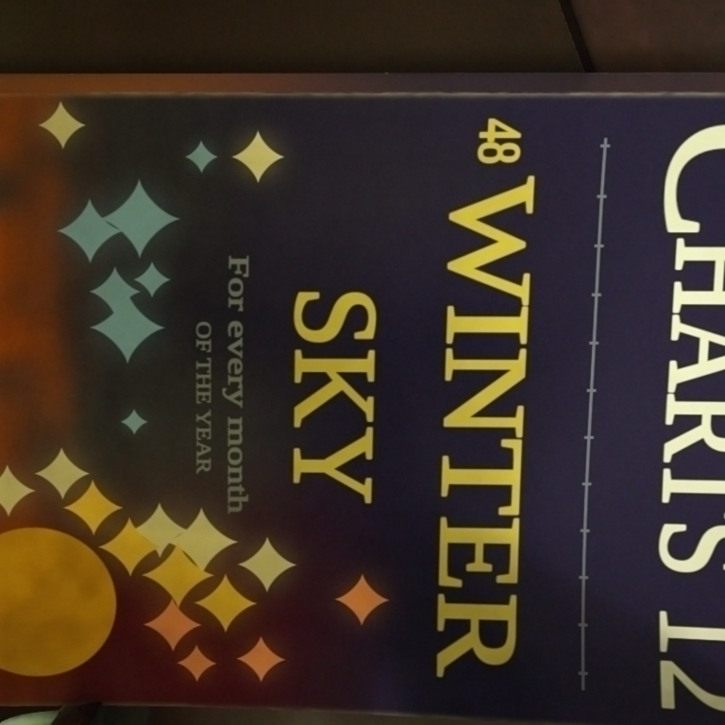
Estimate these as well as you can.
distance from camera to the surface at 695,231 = 12.9 cm
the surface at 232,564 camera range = 13.7 cm
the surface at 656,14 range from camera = 15.5 cm
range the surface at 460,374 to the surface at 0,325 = 7.6 cm
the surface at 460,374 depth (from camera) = 13.2 cm
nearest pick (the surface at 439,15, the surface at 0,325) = the surface at 0,325
